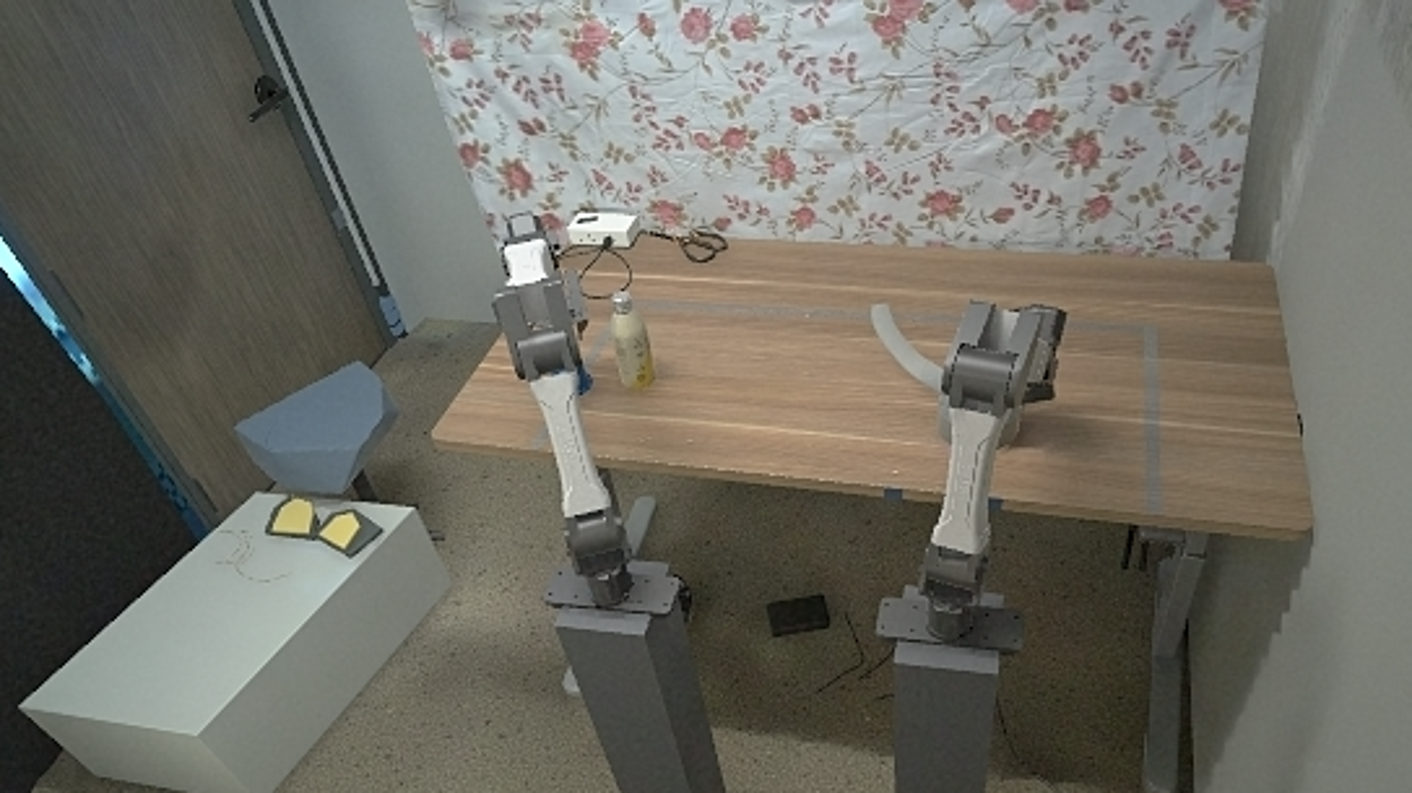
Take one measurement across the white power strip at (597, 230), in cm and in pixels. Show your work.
Real span ≈ 15.9 cm
Edges: (567, 230), (639, 230)
Span in pixels = 639 − 567 = 72 px
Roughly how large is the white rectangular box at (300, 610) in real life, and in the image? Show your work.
Real span ≈ 92.1 cm
Edges: (113, 779), (415, 507)
Span in pixels = √((415 − 113)² + (779 − 507)²) = 406 px
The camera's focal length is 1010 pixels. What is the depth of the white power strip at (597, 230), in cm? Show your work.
Distance from the camera = focal length × real span / span in pixels = 1010 × 15.9 / 72 = 223.0 cm
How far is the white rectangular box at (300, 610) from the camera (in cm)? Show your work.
Distance from the camera = focal length × real span / span in pixels = 1010 × 92.1 / 406 = 229.1 cm
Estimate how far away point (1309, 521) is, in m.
1.48
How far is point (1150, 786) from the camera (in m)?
2.10
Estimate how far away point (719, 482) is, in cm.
292.2
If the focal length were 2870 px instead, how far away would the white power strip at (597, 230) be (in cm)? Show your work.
Distance from the camera = focal length × real span / span in pixels = 2870 × 15.9 / 72 = 633.8 cm
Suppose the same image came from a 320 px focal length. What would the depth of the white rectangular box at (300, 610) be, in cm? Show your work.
Distance from the camera = focal length × real span / span in pixels = 320 × 92.1 / 406 = 72.6 cm
